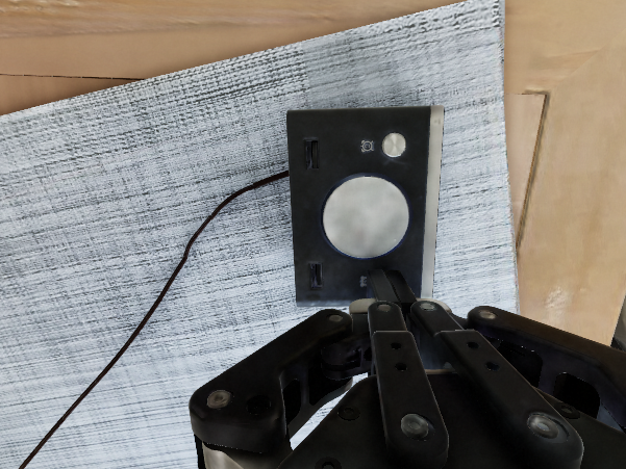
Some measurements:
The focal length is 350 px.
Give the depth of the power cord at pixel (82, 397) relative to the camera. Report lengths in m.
0.241
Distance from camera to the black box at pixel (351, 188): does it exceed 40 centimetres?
no
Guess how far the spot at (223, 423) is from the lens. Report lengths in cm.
7.8
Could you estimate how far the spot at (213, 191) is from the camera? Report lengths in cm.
23.2
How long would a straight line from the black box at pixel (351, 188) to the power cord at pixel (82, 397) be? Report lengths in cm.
23.4
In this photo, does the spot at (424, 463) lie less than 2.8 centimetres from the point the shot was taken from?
no
